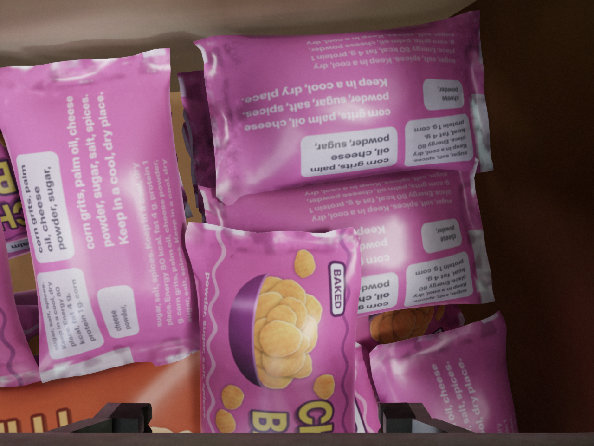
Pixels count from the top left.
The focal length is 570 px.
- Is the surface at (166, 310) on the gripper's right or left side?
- left
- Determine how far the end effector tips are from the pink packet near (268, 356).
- around 1.1 inches
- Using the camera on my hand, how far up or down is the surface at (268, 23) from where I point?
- up 6.1 inches
